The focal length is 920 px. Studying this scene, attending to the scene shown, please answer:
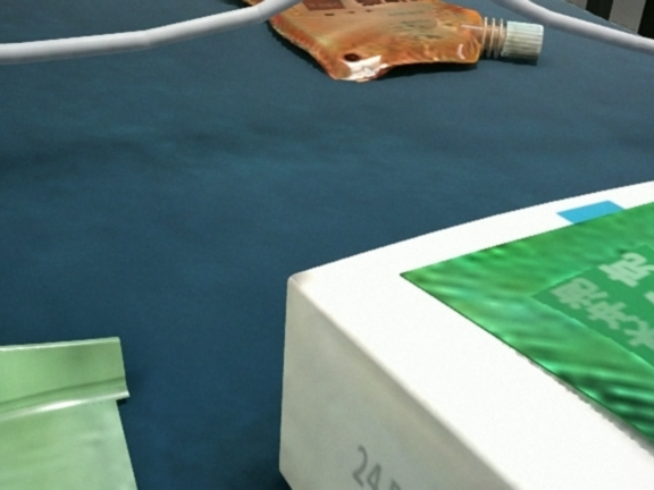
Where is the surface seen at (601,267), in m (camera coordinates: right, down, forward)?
(0.047, 0.004, 0.155)

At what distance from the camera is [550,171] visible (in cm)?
30.3

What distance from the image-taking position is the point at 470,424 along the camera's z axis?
0.391 ft

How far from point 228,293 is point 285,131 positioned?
0.107 m

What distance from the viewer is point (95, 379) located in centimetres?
17.8

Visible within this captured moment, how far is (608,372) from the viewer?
0.423ft

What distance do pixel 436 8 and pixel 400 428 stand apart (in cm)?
34.1

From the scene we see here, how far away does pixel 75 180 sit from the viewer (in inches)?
10.39

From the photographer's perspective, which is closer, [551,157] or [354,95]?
[551,157]

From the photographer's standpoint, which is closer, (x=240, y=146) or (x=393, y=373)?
(x=393, y=373)

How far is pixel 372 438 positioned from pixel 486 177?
173 mm

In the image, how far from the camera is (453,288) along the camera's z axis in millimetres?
147

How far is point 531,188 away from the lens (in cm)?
28.9

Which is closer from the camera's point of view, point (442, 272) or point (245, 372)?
point (442, 272)

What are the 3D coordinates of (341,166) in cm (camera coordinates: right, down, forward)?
(0.4, -2.5, 29.1)

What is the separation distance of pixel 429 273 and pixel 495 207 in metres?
0.130

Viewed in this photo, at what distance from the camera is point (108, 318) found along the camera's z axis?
0.205 meters
